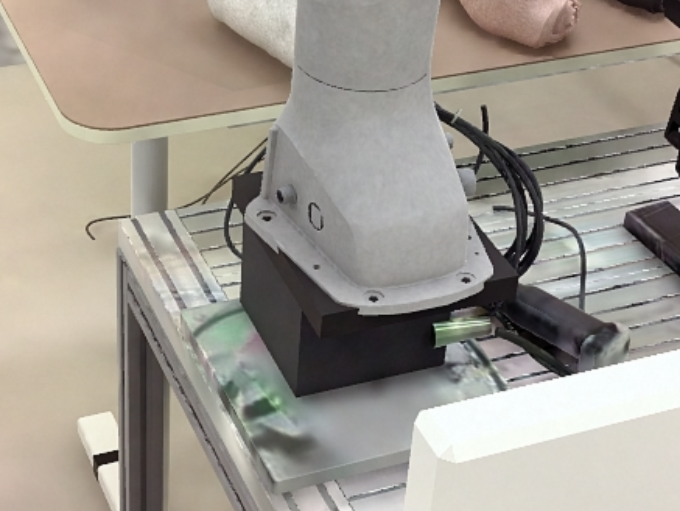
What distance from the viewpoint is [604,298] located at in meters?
1.567

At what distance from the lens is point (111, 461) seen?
235.9 cm

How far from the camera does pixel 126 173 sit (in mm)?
3051

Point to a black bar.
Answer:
(668, 231)

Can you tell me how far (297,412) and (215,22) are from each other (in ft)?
1.556

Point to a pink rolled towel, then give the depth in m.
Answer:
(525, 10), 1.627 m

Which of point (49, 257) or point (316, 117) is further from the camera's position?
point (49, 257)

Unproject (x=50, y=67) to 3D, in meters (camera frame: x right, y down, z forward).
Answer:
(-0.279, -0.181, 1.560)

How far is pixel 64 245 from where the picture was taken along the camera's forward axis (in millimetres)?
2853

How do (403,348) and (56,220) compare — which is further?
(56,220)

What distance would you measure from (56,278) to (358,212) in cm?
160.8

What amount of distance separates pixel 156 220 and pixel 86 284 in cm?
117.6

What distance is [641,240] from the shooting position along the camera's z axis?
1.642m

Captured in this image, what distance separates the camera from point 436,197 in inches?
49.80

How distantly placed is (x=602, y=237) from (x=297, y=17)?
1.696ft

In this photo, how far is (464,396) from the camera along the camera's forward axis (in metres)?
1.406

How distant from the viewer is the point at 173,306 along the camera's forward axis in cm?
151.0

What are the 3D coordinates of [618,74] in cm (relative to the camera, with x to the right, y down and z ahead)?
(59.8, -38.9, 349.3)

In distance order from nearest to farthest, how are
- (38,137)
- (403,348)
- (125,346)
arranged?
(403,348) < (125,346) < (38,137)
